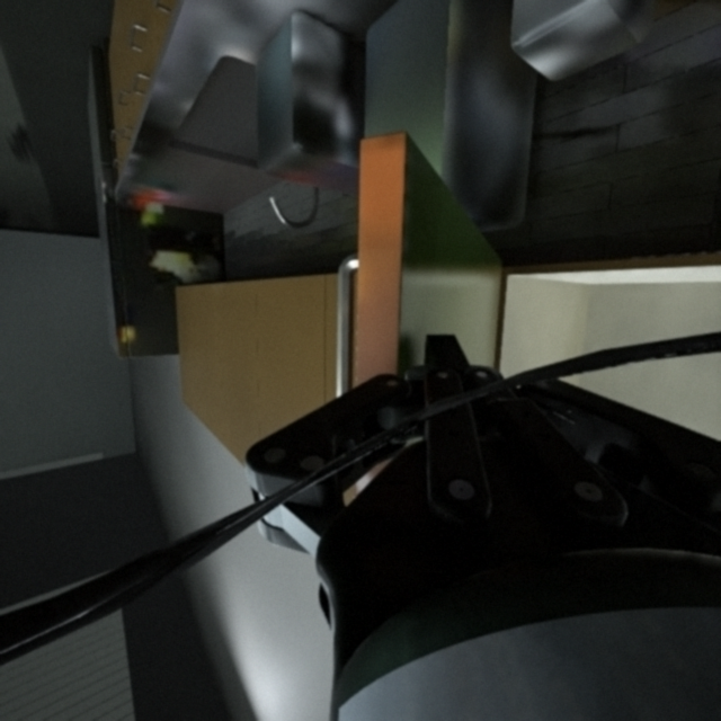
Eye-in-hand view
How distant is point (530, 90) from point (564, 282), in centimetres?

I get 40.0 centimetres.

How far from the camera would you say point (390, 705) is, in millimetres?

About 37 millimetres from the camera.

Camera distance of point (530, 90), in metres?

Estimated at 0.721 metres.

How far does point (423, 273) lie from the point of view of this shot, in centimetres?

Roughly 16.8 centimetres from the viewpoint.

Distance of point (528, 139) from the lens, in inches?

29.2 inches.

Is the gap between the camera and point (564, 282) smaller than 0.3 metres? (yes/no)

no

